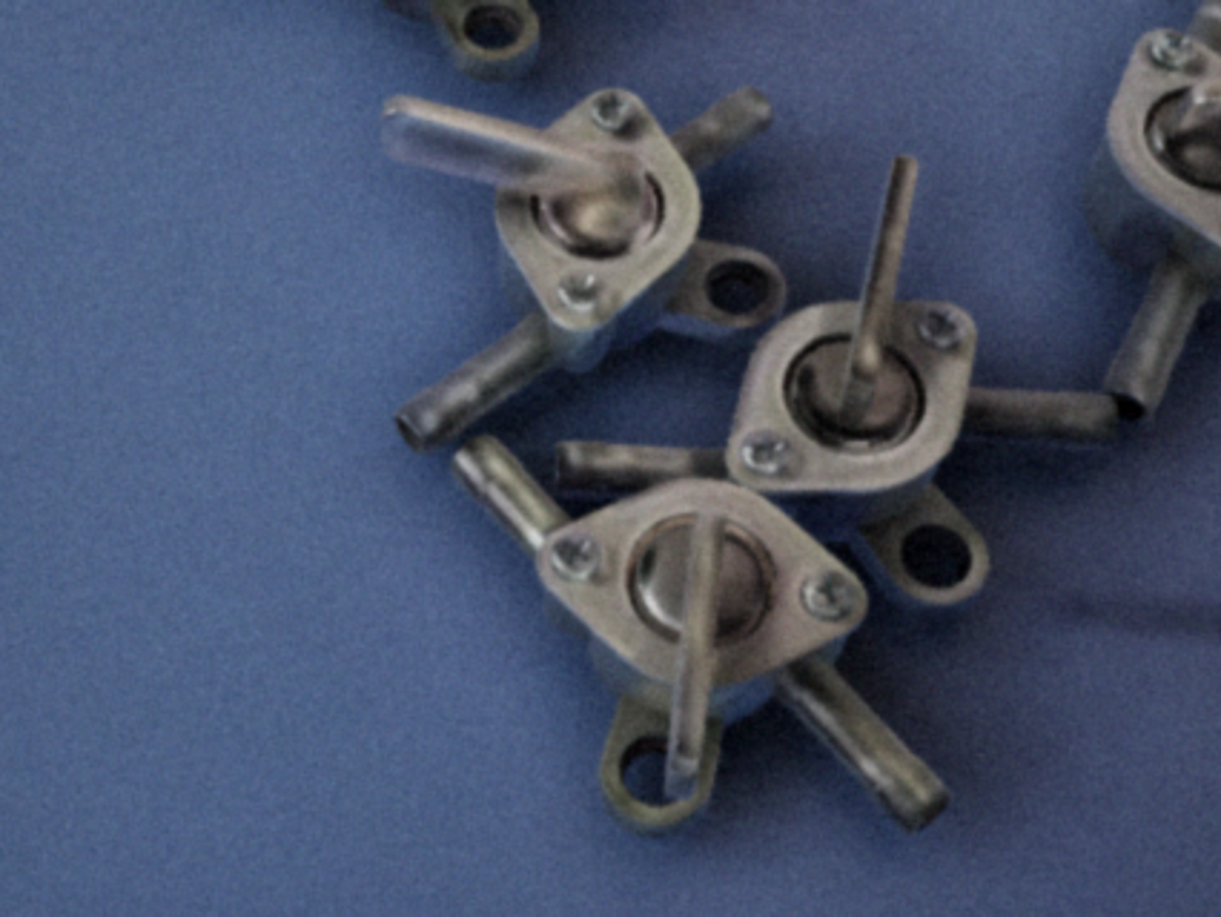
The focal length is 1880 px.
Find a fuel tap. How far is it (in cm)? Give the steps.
Location: (729, 640)
Endpoints: (601, 678), (845, 567)
Span in the image = sqrt((845 - 601)^2 + (678 - 567)^2) = 268 px
Actual span ≈ 2.5 cm
Depth = focal length * actual span / span in the image = 1880 * 2.5 / 268 = 17.5 cm
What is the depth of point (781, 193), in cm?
21.2
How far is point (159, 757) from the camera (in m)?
0.18
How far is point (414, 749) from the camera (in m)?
0.18
